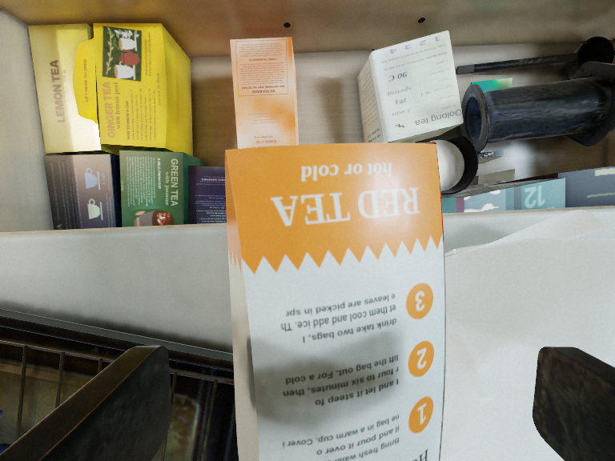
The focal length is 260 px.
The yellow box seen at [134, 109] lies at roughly 290 millimetres from the camera.
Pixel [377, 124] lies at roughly 325 millimetres from the camera.
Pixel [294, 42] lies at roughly 333 millimetres from the camera.
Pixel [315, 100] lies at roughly 362 millimetres from the camera.
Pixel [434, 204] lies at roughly 85 millimetres from the camera.
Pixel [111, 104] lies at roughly 289 millimetres from the camera.
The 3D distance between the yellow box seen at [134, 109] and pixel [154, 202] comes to 106 millimetres.
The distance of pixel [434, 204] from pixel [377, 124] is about 274 millimetres.
